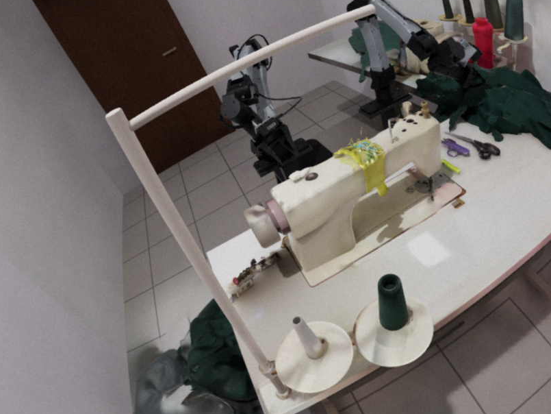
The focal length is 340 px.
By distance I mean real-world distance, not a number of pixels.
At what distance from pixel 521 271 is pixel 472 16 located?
1091 mm

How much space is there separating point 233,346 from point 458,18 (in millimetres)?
1816

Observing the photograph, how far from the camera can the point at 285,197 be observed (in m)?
0.708

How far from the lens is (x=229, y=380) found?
4.329 ft

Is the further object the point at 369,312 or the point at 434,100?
the point at 434,100

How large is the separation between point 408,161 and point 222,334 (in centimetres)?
110.1

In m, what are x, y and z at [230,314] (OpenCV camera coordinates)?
(-0.058, 0.139, 0.430)

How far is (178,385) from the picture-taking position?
1376mm

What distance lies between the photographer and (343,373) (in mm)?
475

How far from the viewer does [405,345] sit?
1.586 feet

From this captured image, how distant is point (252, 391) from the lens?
1308 mm

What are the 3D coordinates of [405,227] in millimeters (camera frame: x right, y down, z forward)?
(326, 49, 821)

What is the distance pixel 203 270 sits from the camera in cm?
37.6

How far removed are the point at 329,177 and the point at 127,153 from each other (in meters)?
0.491

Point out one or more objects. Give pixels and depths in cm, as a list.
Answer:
- red bottle (487, 41): 109.7 cm
- sewing machine hand wheel (268, 232): 71.3 cm
- cream sewing machine (326, 237): 78.4 cm
- yellow cloth (378, 164): 72.1 cm
- dark green fabric (529, 83): 91.0 cm
- grey bag (170, 384): 137.7 cm

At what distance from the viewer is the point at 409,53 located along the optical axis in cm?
132.3

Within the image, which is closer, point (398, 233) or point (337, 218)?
point (337, 218)

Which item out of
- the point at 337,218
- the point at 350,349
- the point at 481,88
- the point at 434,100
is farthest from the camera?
the point at 434,100
